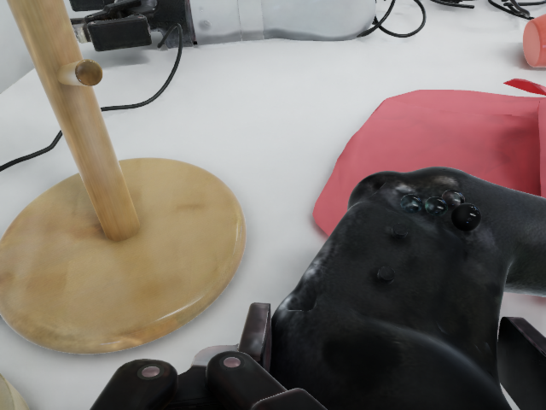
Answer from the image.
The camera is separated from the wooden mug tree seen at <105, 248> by 29.6cm.
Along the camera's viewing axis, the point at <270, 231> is 32.0cm out.
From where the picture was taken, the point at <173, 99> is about 45.3cm away.
